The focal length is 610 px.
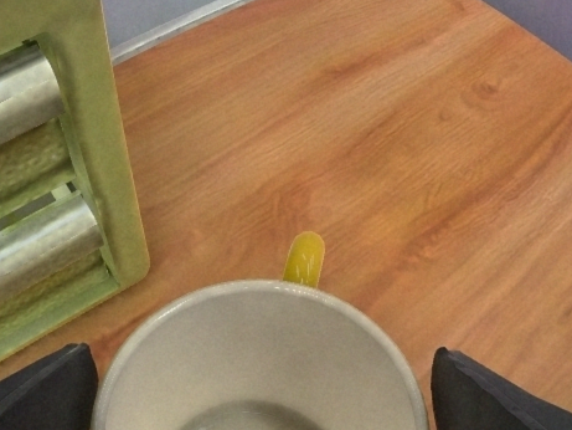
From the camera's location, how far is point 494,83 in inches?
14.03

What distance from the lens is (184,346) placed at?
163 mm

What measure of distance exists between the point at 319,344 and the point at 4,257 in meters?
0.105

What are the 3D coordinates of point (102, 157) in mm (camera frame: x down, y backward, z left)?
(-18, -185, 58)

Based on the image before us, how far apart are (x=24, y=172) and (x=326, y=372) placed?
11.1 centimetres

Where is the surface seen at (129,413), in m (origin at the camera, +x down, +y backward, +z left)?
(0.052, -0.151, 0.041)

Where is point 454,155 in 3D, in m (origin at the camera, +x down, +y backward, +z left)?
(-0.032, -0.317, -0.091)

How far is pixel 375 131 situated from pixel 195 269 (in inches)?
4.95

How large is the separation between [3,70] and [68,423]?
8.8 centimetres

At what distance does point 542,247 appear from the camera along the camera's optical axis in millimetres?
287

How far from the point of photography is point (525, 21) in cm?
47.0

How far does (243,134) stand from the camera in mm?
313

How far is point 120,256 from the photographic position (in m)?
0.230

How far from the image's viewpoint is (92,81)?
0.161m

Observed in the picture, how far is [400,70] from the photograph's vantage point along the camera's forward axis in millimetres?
355

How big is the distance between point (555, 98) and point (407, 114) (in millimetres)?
107

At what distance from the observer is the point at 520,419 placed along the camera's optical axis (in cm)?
9.5

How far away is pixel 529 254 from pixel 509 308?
3.5cm
